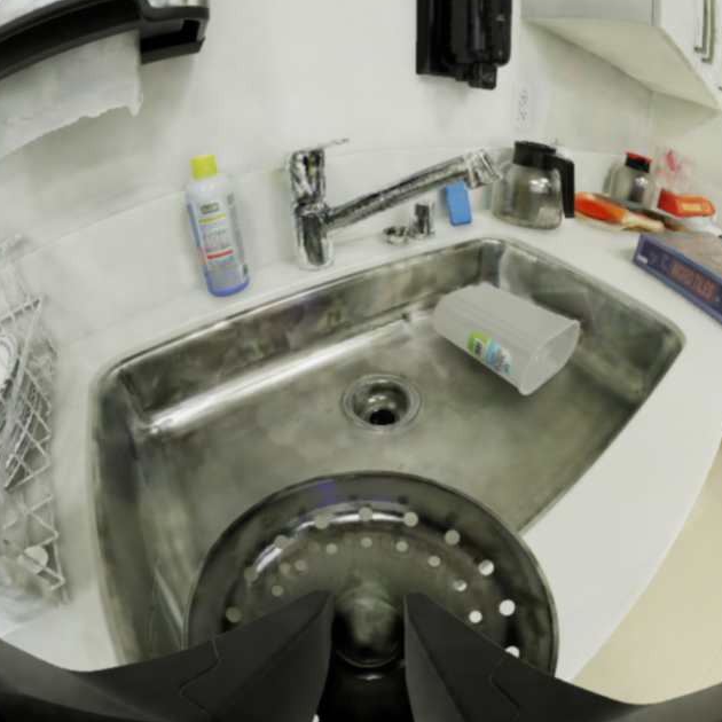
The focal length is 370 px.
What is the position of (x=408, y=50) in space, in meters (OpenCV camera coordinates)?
(0.069, -0.531, 0.464)

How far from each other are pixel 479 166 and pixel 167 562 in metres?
0.576

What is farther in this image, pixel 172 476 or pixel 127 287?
pixel 127 287

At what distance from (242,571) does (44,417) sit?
432 mm

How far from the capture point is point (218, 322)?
0.472 metres

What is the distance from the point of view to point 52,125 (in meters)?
0.221

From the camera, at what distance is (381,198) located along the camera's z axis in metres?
0.443

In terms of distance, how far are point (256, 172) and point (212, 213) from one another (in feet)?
0.385

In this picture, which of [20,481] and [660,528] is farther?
[20,481]

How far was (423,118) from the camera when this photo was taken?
56.2 cm

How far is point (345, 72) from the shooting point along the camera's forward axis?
0.449 m

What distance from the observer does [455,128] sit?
0.606 meters

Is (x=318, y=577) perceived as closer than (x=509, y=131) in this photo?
Yes

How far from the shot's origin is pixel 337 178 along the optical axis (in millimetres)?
545

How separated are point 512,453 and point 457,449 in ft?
0.241

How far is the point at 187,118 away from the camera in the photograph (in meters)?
0.385

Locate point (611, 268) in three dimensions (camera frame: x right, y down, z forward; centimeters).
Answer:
(44.1, -16.4, 52.6)

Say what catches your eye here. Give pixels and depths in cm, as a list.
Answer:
- bottle [222,254]: 45.0 cm
- translucent plastic container [538,339]: 46.5 cm
- steel coffee carafe [532,169]: 60.0 cm
- white wire dish rack [0,481]: 14.8 cm
- sink faucet spout [375,202]: 44.9 cm
